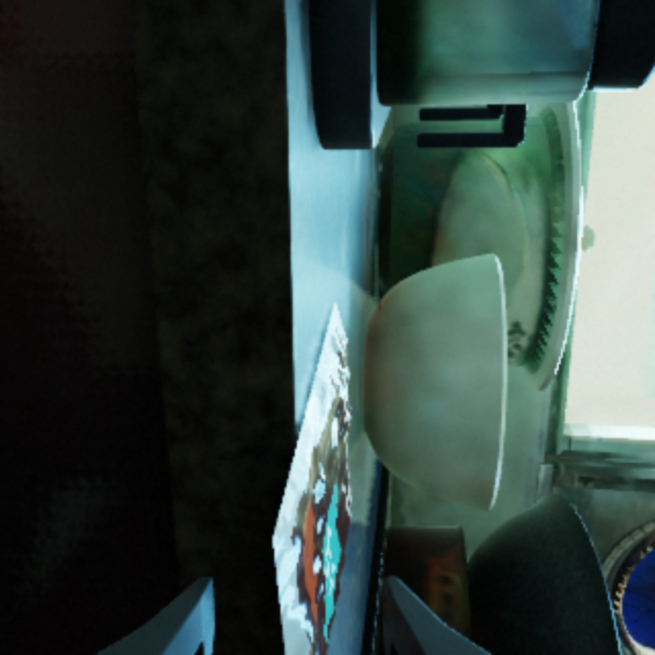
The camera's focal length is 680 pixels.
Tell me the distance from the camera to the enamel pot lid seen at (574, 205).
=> approximately 45.8 centimetres
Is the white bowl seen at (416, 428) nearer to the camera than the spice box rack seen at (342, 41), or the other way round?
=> the spice box rack
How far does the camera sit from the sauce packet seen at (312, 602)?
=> approximately 18.6 centimetres
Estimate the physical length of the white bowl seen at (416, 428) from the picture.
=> approximately 13.5 centimetres
